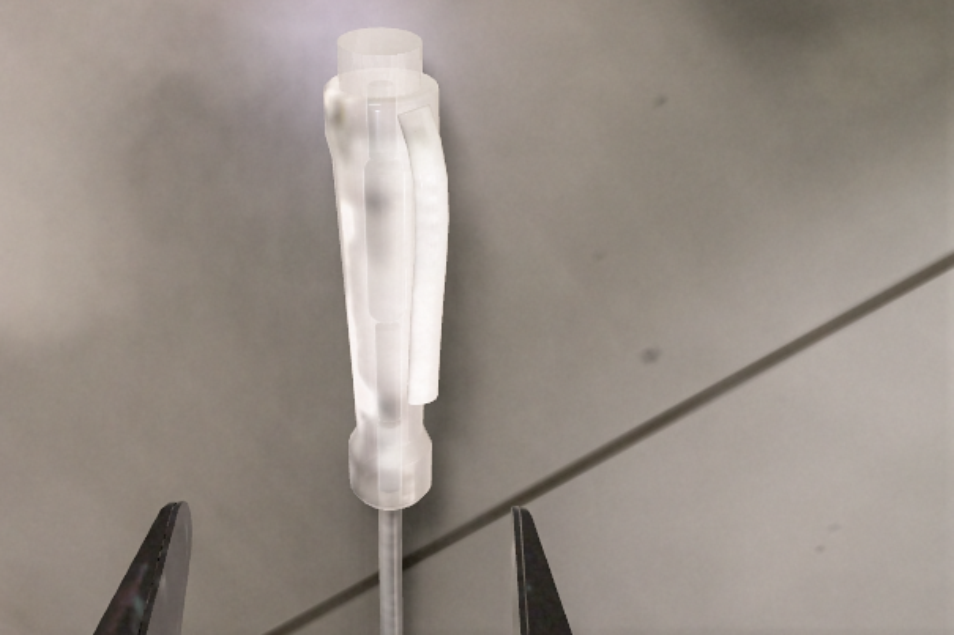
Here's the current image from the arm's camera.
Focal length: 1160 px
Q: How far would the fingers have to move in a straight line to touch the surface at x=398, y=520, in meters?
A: That's about 0.061 m.
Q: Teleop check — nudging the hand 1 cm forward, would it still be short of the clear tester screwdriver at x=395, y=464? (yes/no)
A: Yes
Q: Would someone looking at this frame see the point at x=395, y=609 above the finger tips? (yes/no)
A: No.
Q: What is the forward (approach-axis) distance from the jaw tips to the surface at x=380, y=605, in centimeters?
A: 2.7 cm along the approach axis.
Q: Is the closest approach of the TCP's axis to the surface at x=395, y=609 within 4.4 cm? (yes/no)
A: No
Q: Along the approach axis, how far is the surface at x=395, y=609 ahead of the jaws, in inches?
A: The surface at x=395, y=609: 1.0 in.
